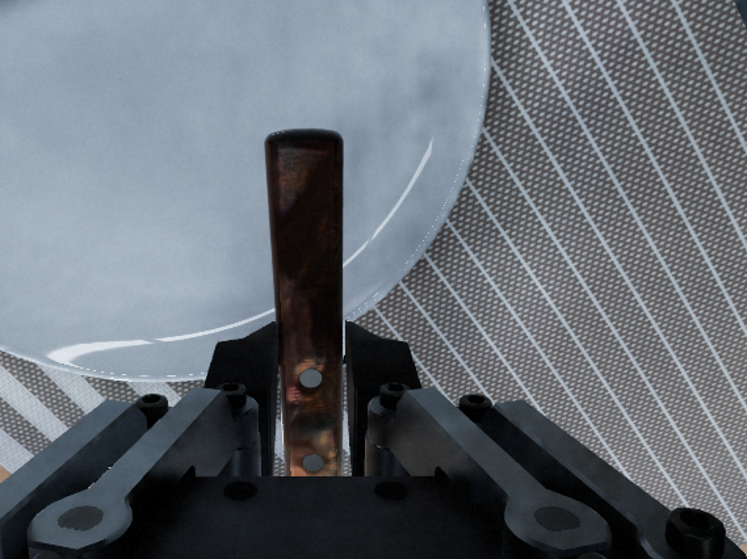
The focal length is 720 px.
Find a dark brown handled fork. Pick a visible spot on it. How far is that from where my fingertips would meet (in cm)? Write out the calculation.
Where the fingertips would meet: pixel (309, 331), depth ~ 19.1 cm
Dark brown handled fork: pixel (309, 252), depth ~ 17.0 cm
Forward = object depth - fingertip depth = 17.0 - 19.1 = -2.1 cm
Right of the fingertips ~ 0.0 cm
Down from the fingertips ~ -2.2 cm
Straight-line distance = sqrt(forward**2 + right**2 + down**2) = sqrt((-2.1)**2 + 0.0**2 + (-2.2)**2) = 3.0 cm
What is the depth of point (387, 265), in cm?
22.7
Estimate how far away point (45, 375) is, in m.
0.265
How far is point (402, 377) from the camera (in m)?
0.136
